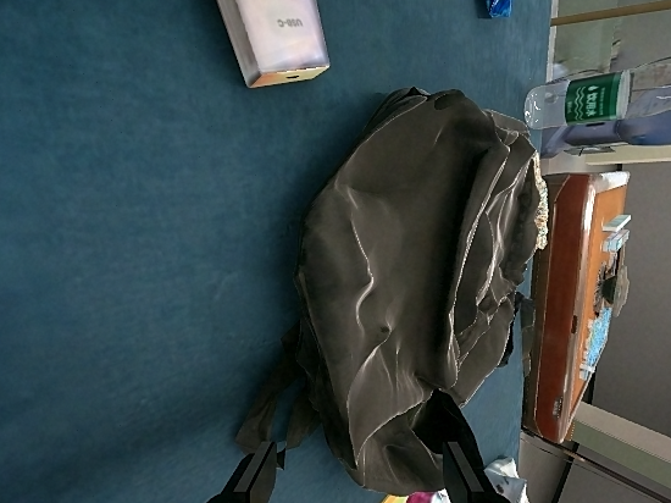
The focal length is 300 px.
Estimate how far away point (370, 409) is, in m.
0.20
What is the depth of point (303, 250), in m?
0.18
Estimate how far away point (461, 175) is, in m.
0.25
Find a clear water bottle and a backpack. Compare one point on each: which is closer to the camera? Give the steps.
Clear water bottle: at (665, 89), depth ≈ 37.0 cm
Backpack: at (441, 165), depth ≈ 24.1 cm
Depths: 24.1 < 37.0
Closer: backpack
